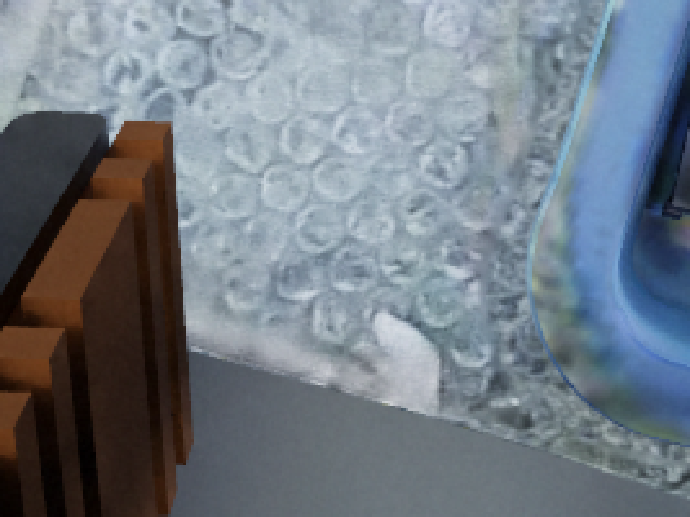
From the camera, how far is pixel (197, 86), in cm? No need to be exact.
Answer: I'd estimate 34 cm.
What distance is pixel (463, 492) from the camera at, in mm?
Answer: Estimated at 1079 mm.
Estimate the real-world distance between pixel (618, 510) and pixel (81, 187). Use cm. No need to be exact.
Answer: approx 103 cm
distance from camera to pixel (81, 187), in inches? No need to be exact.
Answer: Approximately 3 in.
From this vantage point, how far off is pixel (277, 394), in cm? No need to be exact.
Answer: Roughly 109 cm.
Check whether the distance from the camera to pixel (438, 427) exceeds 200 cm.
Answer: no
